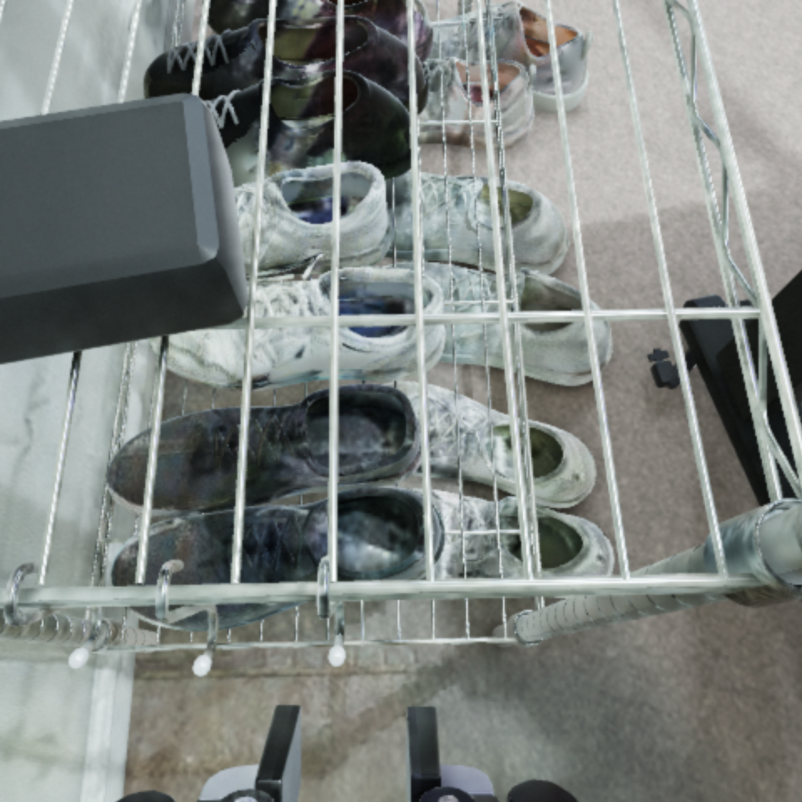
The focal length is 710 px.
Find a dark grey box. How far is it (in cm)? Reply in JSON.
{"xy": [12, 289], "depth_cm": 20.7}
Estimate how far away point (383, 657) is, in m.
0.745
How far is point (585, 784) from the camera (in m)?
0.698
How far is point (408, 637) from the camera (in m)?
0.753
